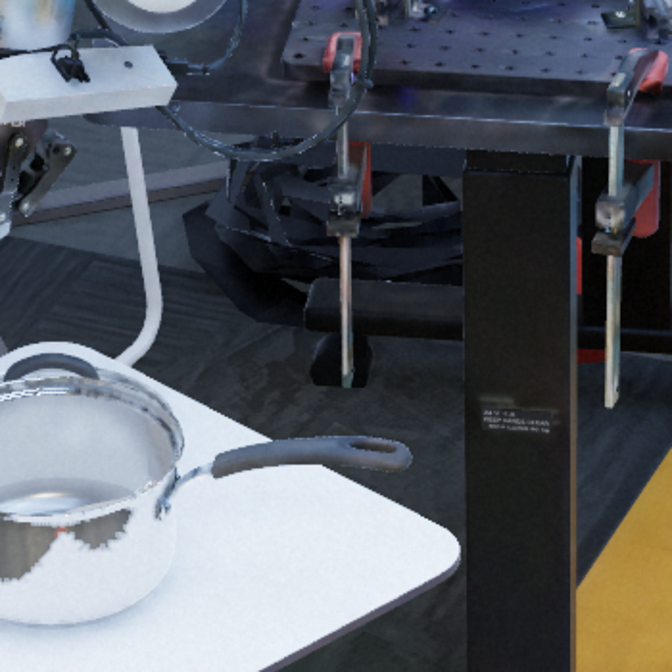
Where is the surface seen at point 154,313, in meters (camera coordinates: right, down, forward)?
(-0.166, -0.020, 5.270)

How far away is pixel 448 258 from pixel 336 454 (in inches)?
62.33

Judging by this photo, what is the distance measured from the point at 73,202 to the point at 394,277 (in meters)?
0.38

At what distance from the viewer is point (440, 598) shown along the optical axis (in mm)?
4927

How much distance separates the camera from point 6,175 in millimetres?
3886

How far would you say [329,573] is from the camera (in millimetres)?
3828

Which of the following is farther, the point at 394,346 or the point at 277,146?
the point at 394,346

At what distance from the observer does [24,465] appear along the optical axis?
387.8cm

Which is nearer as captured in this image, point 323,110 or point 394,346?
point 323,110

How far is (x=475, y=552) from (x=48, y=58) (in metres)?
0.72

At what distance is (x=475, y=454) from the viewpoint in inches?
169.90

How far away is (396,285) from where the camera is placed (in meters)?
5.22

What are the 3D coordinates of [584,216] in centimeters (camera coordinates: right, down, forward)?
(21.9, -10.6, 509.3)

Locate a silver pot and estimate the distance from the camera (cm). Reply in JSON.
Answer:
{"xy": [6, 467], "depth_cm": 387.4}

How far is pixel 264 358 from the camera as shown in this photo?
207.59 inches

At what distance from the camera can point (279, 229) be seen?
17.480ft

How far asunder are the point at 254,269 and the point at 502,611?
1025 mm
